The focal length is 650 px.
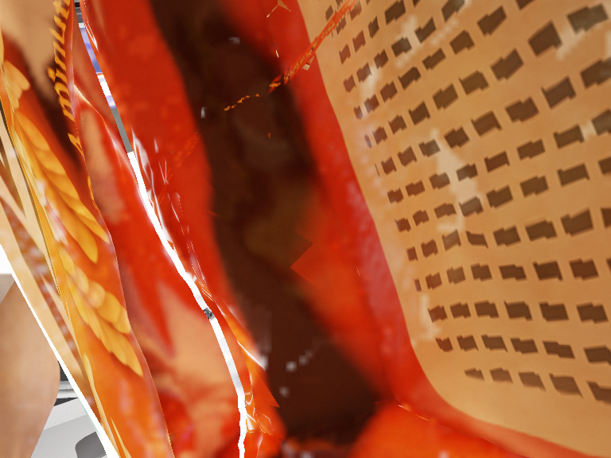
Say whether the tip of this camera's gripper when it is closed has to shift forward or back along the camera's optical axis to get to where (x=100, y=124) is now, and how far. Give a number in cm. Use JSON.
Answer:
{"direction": "forward", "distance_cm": 1.9}

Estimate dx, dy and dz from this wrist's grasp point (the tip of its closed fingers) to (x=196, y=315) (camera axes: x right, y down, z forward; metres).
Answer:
(-0.023, 0.008, 0.017)

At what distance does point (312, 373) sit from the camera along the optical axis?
0.105 meters

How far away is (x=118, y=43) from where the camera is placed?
123 mm

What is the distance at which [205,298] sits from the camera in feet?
0.377

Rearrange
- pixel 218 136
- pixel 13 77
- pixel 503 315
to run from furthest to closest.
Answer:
pixel 218 136 → pixel 13 77 → pixel 503 315

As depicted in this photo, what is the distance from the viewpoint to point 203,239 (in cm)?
11.3

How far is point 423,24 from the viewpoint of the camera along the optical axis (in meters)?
0.068

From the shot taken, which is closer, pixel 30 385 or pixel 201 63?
pixel 30 385

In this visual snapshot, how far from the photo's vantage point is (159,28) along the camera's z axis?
0.118 metres

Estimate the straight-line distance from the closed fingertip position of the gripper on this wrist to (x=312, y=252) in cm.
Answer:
0.9

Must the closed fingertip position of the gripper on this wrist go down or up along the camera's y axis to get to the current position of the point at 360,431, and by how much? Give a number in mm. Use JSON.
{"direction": "down", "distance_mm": 22}

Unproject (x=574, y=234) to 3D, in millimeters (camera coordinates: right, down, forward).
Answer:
(24, 0, 58)

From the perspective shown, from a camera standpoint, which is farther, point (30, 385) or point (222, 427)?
point (222, 427)

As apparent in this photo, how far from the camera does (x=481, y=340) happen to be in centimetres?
7.4

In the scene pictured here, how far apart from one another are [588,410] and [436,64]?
38 mm

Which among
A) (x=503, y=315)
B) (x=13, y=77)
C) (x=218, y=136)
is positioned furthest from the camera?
(x=218, y=136)

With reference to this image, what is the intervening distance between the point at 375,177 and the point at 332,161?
11 millimetres

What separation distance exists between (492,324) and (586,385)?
13mm

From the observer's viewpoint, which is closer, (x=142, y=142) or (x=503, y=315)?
(x=503, y=315)

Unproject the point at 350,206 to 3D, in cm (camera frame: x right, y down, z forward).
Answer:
(0.7, -0.3, 9.5)

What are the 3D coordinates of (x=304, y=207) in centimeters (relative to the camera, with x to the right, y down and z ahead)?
(0.0, -0.4, 10.4)

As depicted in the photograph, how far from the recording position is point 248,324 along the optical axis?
11.0 cm

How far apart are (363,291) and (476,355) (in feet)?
0.084

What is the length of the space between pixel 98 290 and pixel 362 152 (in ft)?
0.129

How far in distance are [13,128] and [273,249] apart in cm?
4.9

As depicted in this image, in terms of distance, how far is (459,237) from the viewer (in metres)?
0.074
